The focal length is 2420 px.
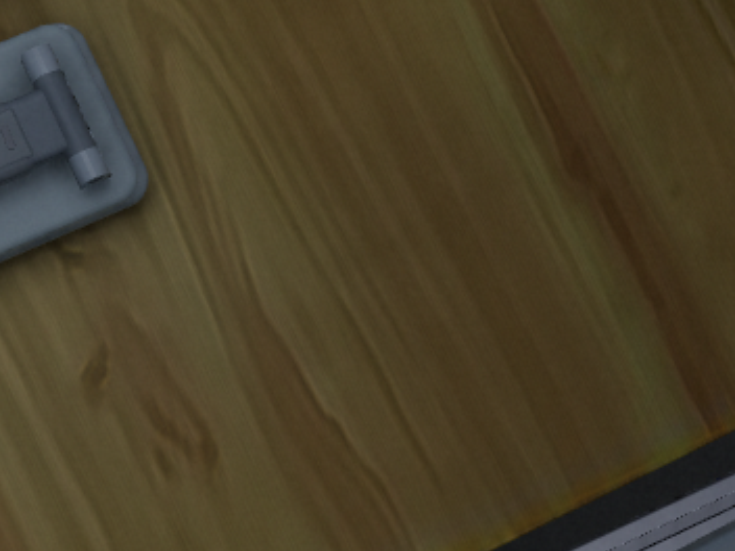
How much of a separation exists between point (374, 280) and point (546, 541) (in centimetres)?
78.1

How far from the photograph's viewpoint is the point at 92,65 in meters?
0.800

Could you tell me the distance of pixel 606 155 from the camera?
0.835 meters

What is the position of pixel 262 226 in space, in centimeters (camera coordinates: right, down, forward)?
(-3.5, -1.6, 80.9)

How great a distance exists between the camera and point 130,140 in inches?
31.40

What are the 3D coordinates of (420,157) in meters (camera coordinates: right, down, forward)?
(0.018, -0.040, 0.823)

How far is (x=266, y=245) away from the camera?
0.808 meters

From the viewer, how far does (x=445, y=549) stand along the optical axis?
79.9 cm

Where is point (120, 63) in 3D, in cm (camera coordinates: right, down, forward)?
(-8.3, -7.1, 81.0)

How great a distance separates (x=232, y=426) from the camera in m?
0.794

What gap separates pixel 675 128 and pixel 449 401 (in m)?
0.127

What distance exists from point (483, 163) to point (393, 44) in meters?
0.051

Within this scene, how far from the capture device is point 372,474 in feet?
2.623

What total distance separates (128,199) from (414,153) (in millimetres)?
100

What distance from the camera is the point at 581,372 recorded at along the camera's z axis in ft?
2.687

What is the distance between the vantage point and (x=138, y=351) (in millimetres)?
793

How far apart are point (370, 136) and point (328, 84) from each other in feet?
0.075
